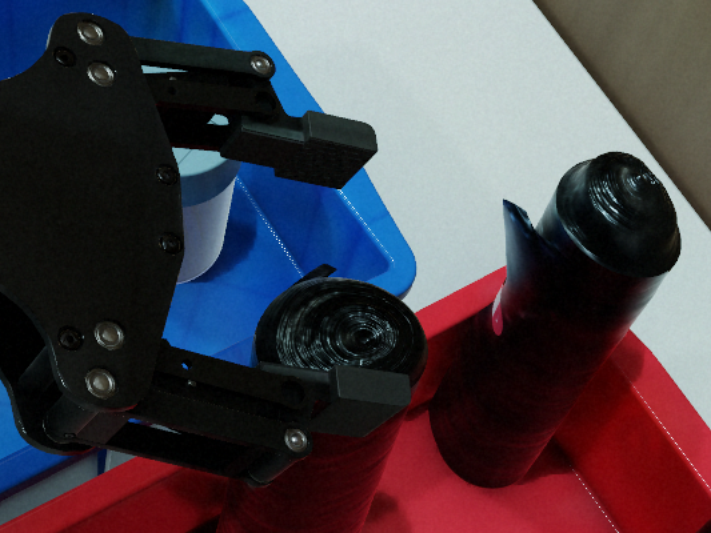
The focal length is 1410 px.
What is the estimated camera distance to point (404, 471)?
51.9 centimetres

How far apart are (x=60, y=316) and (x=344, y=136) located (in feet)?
0.299

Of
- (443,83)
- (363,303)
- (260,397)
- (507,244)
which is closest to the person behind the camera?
(260,397)

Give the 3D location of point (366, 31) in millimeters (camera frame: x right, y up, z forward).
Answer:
(5, 104, 622)

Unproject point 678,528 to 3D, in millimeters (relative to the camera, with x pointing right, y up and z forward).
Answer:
(111, -90, 485)

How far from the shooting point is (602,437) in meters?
0.504

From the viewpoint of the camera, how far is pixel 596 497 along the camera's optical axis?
526 mm

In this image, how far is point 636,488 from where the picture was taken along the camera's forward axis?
498 mm

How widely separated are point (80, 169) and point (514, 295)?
18.9 cm

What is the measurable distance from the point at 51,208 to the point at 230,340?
0.871 ft

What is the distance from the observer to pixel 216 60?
31.6 centimetres

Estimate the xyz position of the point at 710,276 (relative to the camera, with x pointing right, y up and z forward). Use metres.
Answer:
(0.148, -0.004, 0.589)

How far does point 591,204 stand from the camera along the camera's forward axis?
39.0 centimetres

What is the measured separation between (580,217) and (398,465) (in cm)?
16.1

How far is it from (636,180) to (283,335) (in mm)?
113

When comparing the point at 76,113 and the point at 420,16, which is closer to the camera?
the point at 76,113

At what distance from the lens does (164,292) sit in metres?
0.276

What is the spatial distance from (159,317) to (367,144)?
0.258ft

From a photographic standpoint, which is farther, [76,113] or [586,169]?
[586,169]

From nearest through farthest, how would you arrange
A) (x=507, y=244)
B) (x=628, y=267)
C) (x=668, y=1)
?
(x=628, y=267)
(x=507, y=244)
(x=668, y=1)

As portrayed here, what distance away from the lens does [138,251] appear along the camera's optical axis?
0.277 meters

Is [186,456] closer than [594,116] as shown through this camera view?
Yes

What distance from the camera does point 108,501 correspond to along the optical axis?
0.425 metres
